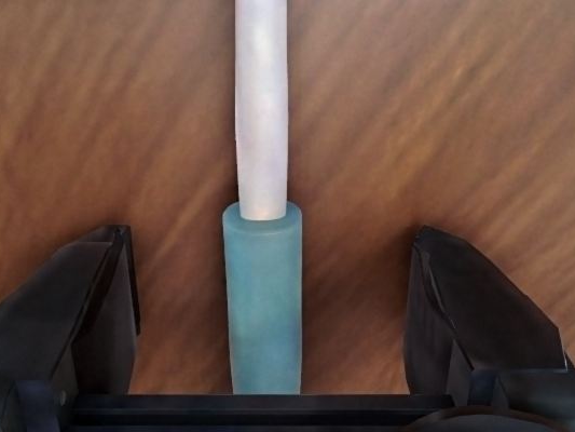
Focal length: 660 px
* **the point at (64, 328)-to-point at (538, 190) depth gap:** 1.2 inches
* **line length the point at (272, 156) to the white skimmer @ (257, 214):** 0.4 inches
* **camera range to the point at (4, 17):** 4.3 inches
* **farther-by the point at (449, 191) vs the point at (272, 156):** 0.9 inches
